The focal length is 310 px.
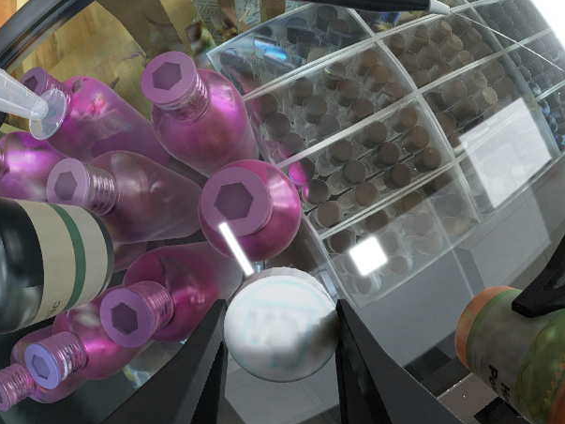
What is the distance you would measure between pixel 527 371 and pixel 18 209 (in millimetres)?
188

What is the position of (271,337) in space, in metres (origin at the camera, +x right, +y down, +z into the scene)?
(-0.004, 0.043, 0.100)

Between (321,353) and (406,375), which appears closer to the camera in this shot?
(406,375)

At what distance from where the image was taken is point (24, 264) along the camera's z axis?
74 millimetres

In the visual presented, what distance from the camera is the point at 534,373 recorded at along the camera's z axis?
6.8cm

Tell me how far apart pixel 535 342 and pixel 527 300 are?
0.068 feet

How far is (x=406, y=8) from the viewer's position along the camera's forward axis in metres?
0.127

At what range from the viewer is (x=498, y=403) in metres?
0.432

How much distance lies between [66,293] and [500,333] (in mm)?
176

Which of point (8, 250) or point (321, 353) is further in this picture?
point (321, 353)

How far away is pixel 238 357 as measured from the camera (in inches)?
3.93

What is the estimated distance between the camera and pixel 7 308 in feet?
0.220

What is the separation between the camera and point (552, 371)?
61 millimetres

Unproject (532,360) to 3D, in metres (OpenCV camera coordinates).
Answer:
(0.087, 0.051, 0.072)

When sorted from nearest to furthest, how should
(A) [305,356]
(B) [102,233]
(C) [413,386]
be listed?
(C) [413,386] → (A) [305,356] → (B) [102,233]

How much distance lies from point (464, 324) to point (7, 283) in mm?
187

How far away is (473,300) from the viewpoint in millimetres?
128
